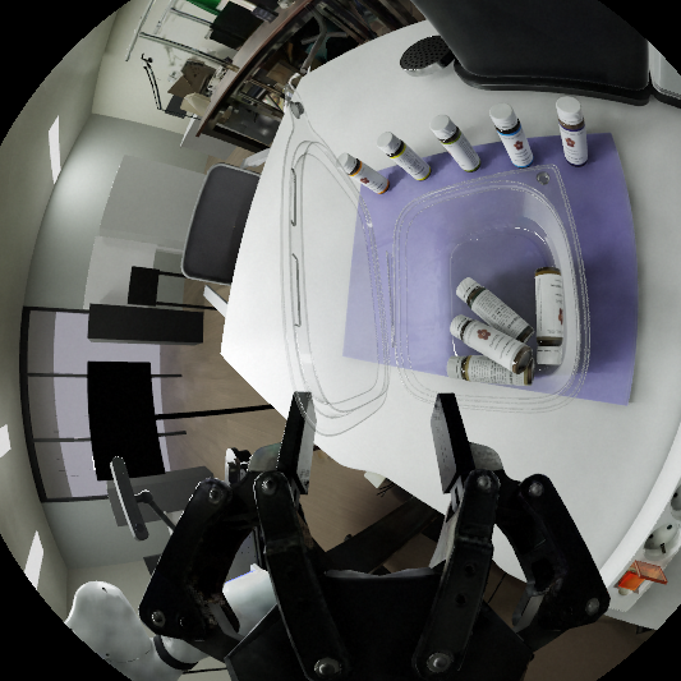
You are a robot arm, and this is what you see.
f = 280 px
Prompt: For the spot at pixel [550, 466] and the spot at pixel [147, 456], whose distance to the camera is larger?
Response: The spot at pixel [147, 456].

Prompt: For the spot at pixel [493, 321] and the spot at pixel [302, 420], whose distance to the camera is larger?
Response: The spot at pixel [493, 321].

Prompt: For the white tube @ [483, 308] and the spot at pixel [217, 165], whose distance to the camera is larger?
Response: The spot at pixel [217, 165].

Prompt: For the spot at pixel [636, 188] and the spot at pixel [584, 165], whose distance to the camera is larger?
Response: The spot at pixel [584, 165].

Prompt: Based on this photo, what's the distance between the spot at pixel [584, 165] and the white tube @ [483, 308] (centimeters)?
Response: 18.3 cm.

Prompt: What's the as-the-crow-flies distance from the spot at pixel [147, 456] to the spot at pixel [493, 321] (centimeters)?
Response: 107.4 cm.

